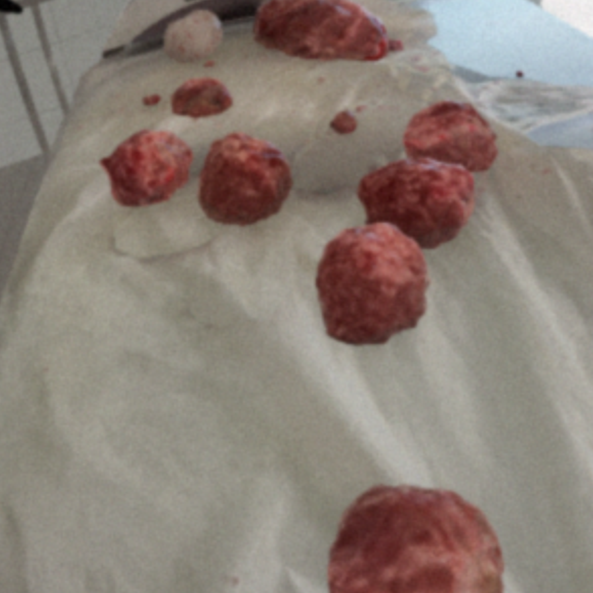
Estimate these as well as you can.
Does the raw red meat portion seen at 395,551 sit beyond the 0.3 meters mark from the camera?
No
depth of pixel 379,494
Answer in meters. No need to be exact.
0.23 meters
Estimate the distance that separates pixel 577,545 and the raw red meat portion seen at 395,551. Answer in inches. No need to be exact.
4 inches
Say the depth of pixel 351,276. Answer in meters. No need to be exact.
0.32 meters
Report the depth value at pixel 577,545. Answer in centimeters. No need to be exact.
23 centimeters
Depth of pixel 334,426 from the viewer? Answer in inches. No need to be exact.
12 inches
